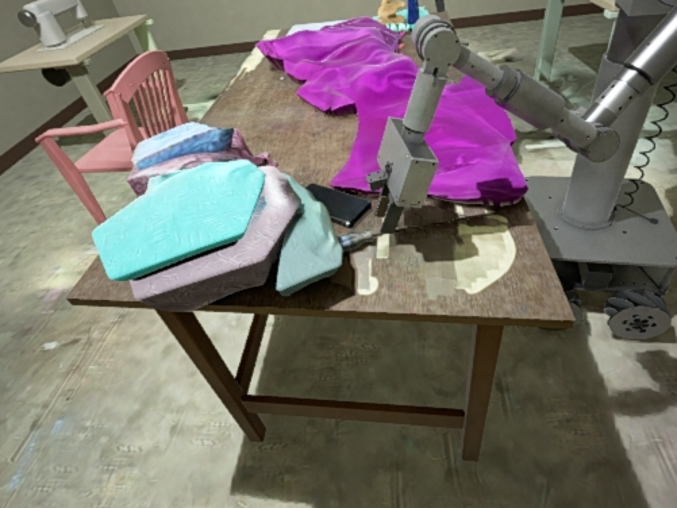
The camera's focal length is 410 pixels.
Prompt: Kindly provide the distance between the pale mauve cloth at (207, 272) and the light blue fabric at (179, 142). I need it in inches. Just the number.
Response: 12.3

Prompt: Judge whether the point at (333, 503) lies more than 30 inches away from the camera. Yes or no?
Response: Yes.

Prompt: Can you see whether the pink-red chair at (126, 85) or the pale mauve cloth at (207, 272) is farther from the camera?
Response: pink-red chair

Prompt: Distance to the light blue fabric at (179, 142) exceeds distance to the turquoise cloth at (197, 199) by how much in inches? Just the number.
Response: 5.0

Prompt: What is the distance between the camera and the point at (281, 308) in inches? Just the number.
Response: 26.6

Prompt: How far is the point at (496, 276) from where the picture was taken in inches? Just the number.
Response: 25.5

